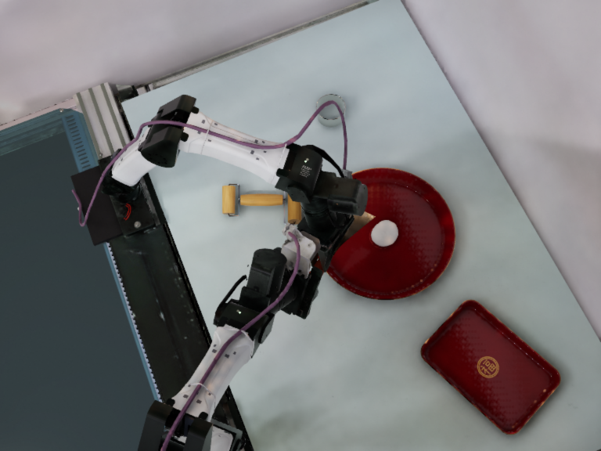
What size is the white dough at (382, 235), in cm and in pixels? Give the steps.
Real span ≈ 6.0 cm
Edge pixels: (375, 243), (395, 223)
Span in the image = √((395 - 375)² + (243 - 223)²) = 28 px
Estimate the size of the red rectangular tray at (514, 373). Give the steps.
Real span ≈ 24.2 cm
Edge pixels: (443, 322), (538, 408)
Span in the image = √((538 - 443)² + (408 - 322)²) = 128 px
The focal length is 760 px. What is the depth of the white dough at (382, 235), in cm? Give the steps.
Distance = focal length · real span / span in the image = 760 · 6.0 / 28 = 162.9 cm
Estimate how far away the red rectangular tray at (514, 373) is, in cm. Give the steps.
Distance = focal length · real span / span in the image = 760 · 24.2 / 128 = 143.7 cm
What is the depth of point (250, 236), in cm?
165.4
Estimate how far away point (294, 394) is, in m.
1.518
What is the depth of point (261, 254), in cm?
127.4
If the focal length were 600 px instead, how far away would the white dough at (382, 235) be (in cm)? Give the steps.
Distance = focal length · real span / span in the image = 600 · 6.0 / 28 = 128.6 cm
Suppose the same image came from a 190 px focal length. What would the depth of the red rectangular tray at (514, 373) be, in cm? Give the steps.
Distance = focal length · real span / span in the image = 190 · 24.2 / 128 = 35.9 cm
